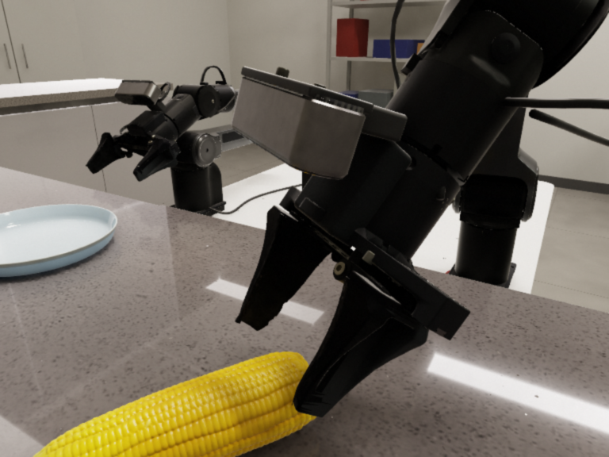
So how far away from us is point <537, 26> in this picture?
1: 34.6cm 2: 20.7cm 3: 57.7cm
2
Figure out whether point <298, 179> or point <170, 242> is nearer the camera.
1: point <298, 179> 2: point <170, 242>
2
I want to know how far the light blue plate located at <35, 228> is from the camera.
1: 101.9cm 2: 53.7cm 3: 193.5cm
2
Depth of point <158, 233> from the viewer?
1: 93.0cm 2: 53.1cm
2
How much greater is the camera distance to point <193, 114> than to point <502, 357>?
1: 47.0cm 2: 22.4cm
1
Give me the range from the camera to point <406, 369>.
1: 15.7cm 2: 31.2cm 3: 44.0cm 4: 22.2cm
2
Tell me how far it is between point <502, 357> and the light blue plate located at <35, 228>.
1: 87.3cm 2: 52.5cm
2
